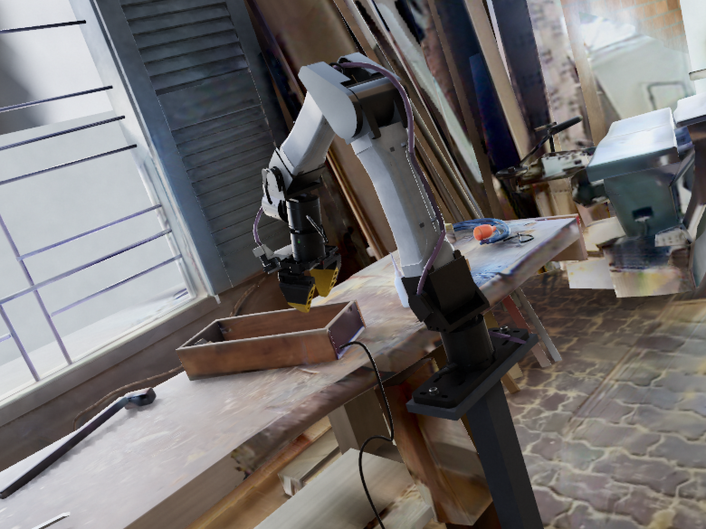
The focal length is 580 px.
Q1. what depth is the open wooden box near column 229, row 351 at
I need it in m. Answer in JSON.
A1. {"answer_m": 1.08}

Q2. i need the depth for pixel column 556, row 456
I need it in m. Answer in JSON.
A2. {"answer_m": 1.68}

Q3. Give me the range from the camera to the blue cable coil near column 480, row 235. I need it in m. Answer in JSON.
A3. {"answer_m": 1.38}

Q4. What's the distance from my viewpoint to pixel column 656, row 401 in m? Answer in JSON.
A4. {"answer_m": 1.78}

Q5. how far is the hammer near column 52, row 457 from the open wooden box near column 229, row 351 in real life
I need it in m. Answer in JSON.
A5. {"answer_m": 0.34}

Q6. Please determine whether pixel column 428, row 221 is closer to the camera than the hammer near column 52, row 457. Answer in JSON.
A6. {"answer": true}

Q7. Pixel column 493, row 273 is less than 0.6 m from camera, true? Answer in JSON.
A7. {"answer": false}

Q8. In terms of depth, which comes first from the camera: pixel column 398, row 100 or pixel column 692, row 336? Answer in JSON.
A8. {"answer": "pixel column 398, row 100"}

